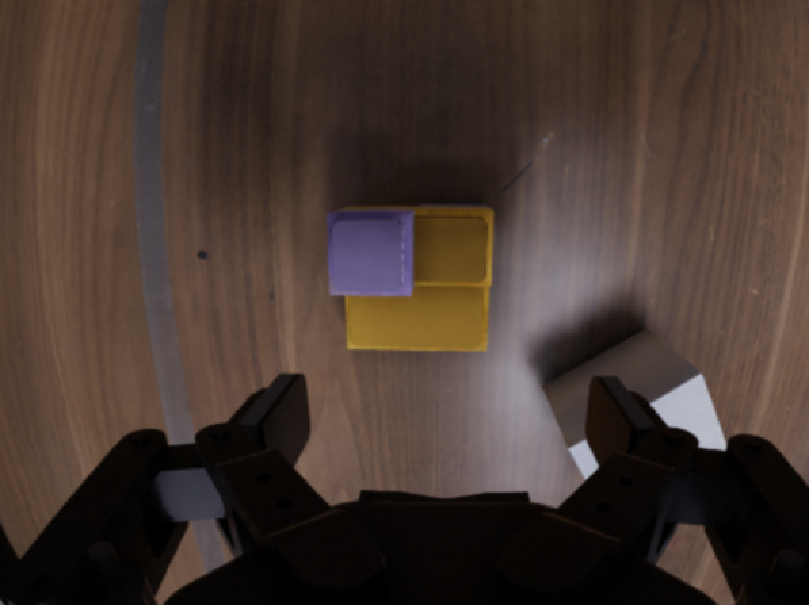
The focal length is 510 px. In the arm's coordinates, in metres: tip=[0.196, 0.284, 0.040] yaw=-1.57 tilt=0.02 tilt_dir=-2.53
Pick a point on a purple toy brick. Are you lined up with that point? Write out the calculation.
Purple toy brick: at (381, 245)
Going straight down, the gripper lands at: (448, 330)
Error right in the image ≈ -0.025 m
Error up in the image ≈ 0.041 m
Image right, in the arm's axes = (cos(yaw), sin(yaw)) = (cos(-1.57), sin(-1.57)) = (0.001, -1.000)
Image up, in the arm's axes = (-sin(yaw), cos(yaw)) = (1.000, 0.001)
Move = error right * image right + error up * image up = -0.025 * (0.001, -1.000) + 0.041 * (1.000, 0.001) = (0.041, 0.025) m
Target = tip + move = (0.196, 0.284) + (0.041, 0.025) = (0.237, 0.309) m
Distance to move = sqrt(0.041^2 + 0.025^2) = 0.048 m
Lined up (within 0.02 m)? 0.048 >= 0.02, so no
